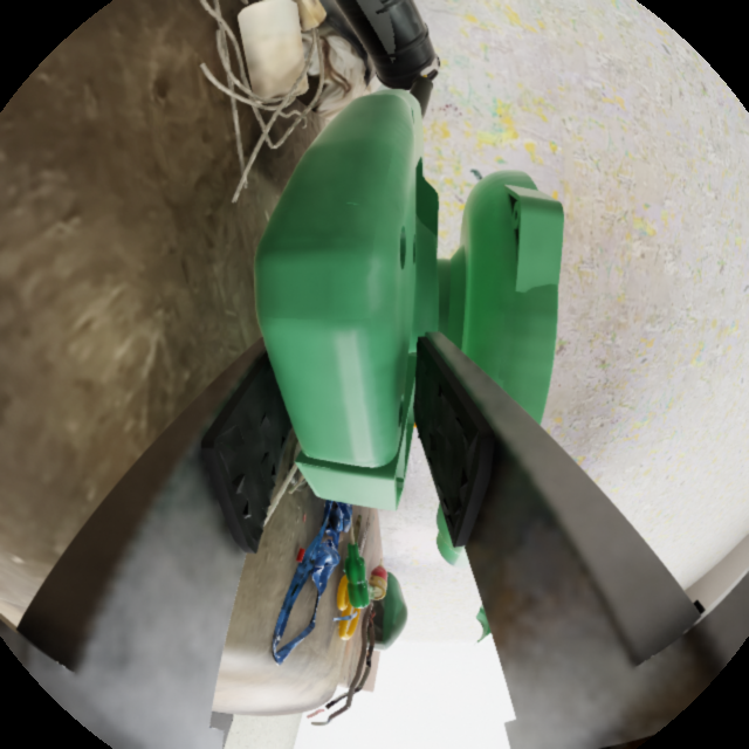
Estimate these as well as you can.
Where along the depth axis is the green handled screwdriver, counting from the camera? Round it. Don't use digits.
twenty-six centimetres
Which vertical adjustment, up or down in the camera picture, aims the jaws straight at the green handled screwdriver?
down
